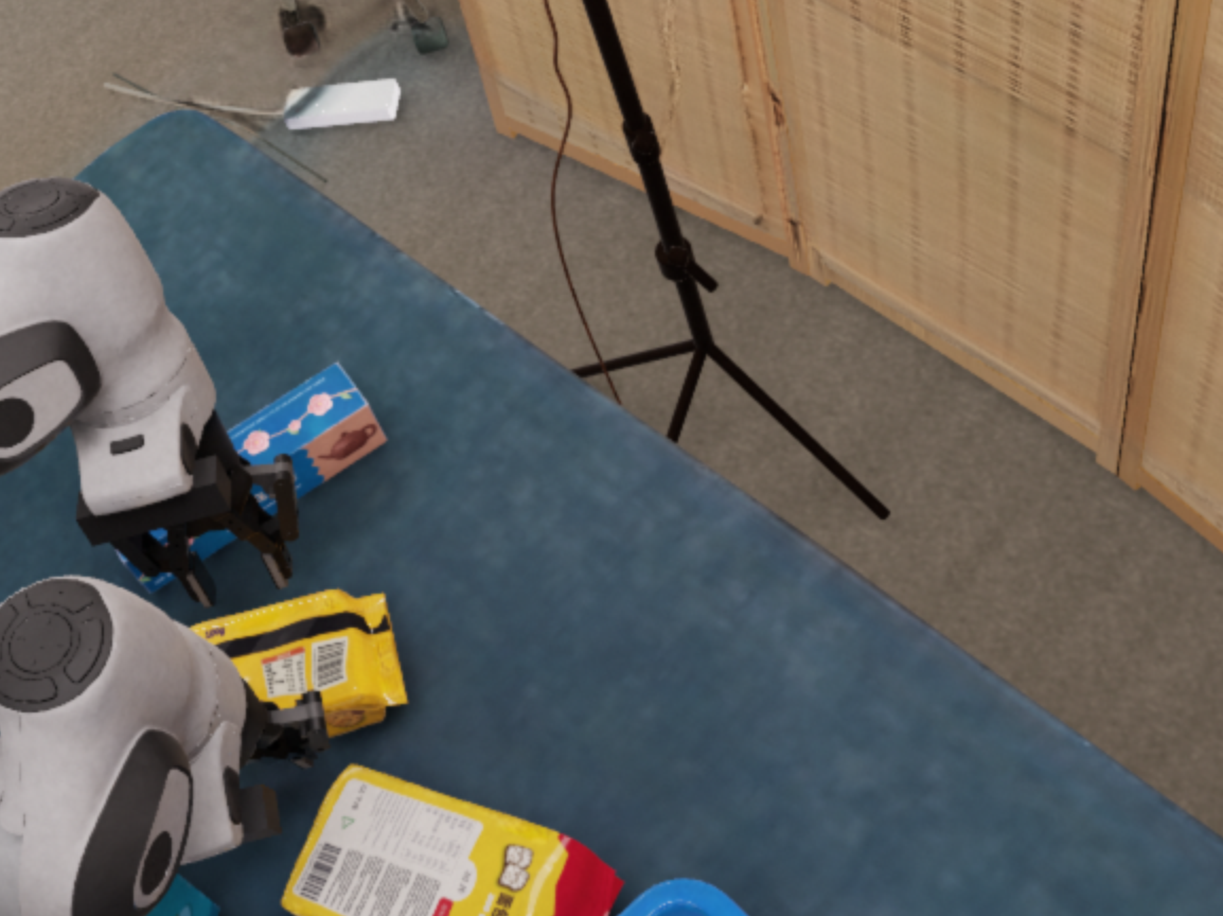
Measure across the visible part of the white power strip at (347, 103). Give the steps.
Real size: about 17.6 cm
Endpoints: (284, 110), (398, 98)
Apparent size = sqrt((398 - 284)^2 + (110 - 98)^2) = 115 px
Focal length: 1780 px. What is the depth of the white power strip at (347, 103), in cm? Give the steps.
Distance from the camera = focal length * real size / apparent size = 1780 * 17.6 / 115 = 272.4 cm
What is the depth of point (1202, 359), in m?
1.768
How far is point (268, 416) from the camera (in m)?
1.319
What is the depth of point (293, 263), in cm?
146.5
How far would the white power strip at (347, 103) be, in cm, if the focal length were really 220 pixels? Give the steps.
Distance from the camera = focal length * real size / apparent size = 220 * 17.6 / 115 = 33.7 cm
